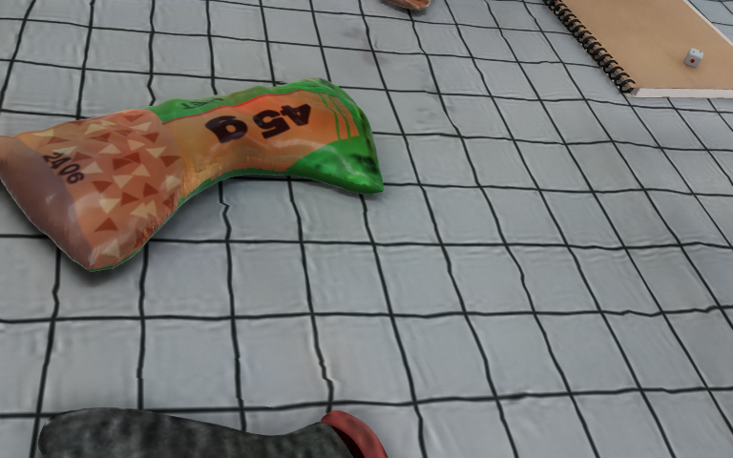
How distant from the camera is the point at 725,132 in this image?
1.797 feet

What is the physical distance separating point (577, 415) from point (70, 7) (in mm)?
394

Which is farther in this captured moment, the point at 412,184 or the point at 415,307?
the point at 412,184

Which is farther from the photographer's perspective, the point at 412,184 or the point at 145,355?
the point at 412,184

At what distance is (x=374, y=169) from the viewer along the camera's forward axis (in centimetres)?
41.4

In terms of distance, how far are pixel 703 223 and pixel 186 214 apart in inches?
12.04

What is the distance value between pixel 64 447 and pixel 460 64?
375 millimetres

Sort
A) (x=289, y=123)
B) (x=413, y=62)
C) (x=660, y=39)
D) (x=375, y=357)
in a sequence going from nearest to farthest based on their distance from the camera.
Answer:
(x=375, y=357) → (x=289, y=123) → (x=413, y=62) → (x=660, y=39)

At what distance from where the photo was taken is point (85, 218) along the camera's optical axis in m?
0.335

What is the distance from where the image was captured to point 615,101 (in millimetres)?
545

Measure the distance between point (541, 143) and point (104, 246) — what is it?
286mm

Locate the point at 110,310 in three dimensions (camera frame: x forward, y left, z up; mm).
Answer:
(327, 111, -35)

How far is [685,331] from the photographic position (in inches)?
15.44

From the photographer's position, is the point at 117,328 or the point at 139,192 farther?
the point at 139,192

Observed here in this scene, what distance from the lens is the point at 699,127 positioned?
0.545 meters

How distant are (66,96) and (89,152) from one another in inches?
3.39

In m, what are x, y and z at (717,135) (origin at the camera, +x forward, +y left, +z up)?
(0.542, -0.251, 0.067)

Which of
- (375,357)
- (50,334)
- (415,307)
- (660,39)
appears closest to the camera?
(50,334)

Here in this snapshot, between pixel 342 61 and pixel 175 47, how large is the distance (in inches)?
4.30

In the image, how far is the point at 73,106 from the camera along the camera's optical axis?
1.376ft

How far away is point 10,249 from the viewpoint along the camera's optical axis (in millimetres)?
340

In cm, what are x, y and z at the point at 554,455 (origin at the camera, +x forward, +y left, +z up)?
(32.1, -7.9, -9.6)

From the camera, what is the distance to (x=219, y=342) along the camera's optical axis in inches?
12.89
